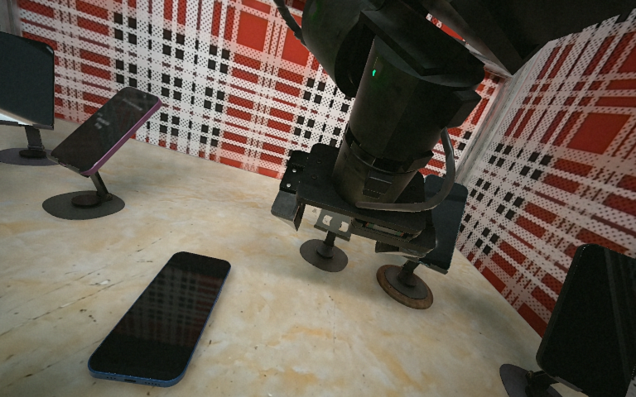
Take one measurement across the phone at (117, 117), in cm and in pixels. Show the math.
True span: about 14.2 cm
Endpoints: (70, 165), (144, 91)
Apparent span = sqrt((144 - 70)^2 + (165 - 91)^2) = 105 px
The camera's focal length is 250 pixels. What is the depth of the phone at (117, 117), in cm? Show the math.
Distance = focal length * true span / apparent span = 250 * 14.2 / 105 = 33.8 cm
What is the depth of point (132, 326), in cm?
21.9
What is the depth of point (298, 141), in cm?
73.6
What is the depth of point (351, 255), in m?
0.450
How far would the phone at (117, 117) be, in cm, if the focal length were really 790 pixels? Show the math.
Distance = focal length * true span / apparent span = 790 * 14.2 / 105 = 106.8 cm
